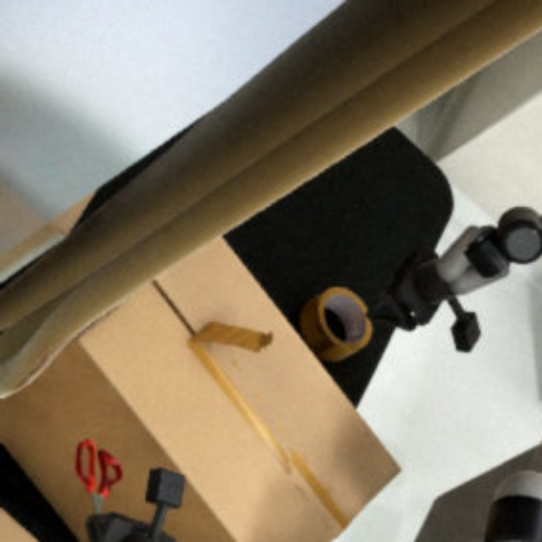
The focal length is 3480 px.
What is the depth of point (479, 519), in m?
4.545
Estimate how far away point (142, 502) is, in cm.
442.3
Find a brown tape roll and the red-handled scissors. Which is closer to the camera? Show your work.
Brown tape roll: pixel (309, 330), depth: about 489.2 cm
Red-handled scissors: pixel (104, 479), depth: about 428.9 cm
Depths: 428.9 < 489.2
Closer: red-handled scissors
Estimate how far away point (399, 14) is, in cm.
332.4
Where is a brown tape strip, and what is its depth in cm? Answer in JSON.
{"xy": [205, 332], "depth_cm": 443.3}
